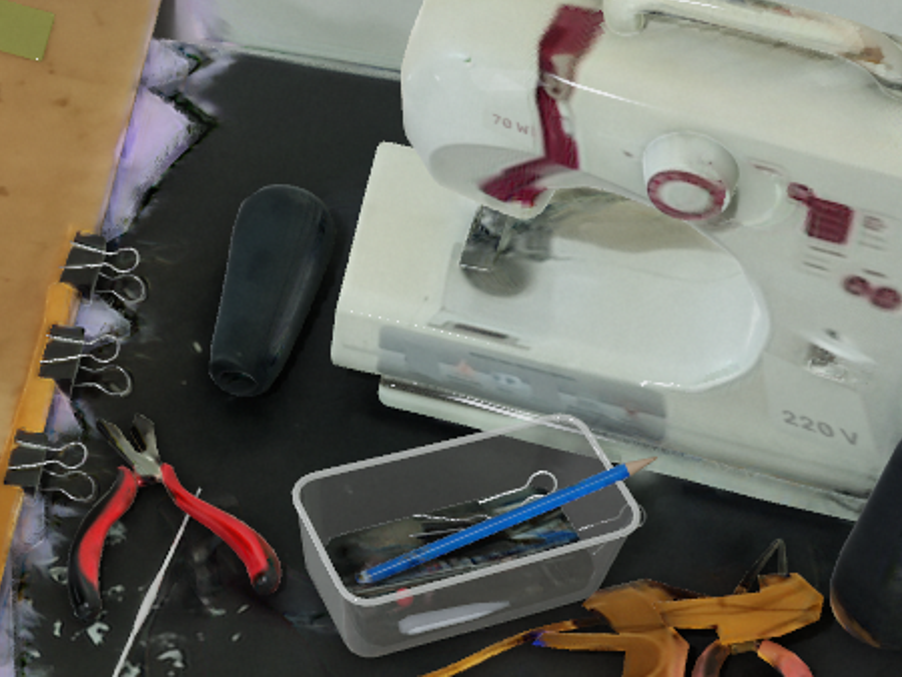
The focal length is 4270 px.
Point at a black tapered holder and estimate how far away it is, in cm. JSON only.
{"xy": [892, 557], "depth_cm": 200.5}
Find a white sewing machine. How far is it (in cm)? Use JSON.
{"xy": [586, 303], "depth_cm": 209.2}
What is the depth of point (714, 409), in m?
2.056
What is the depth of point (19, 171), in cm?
220.5
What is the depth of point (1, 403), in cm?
209.9
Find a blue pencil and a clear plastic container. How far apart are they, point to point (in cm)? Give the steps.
Blue pencil: at (518, 511), depth: about 203.8 cm
Clear plastic container: at (389, 487), depth: about 205.8 cm
Gap across the image: about 6.0 cm
Depth gap = 205.8 - 203.8 = 2.0 cm
Straight-line distance = sqrt(gap across the image^2 + depth gap^2) = sqrt(6.0^2 + 2.0^2) = 6.3 cm
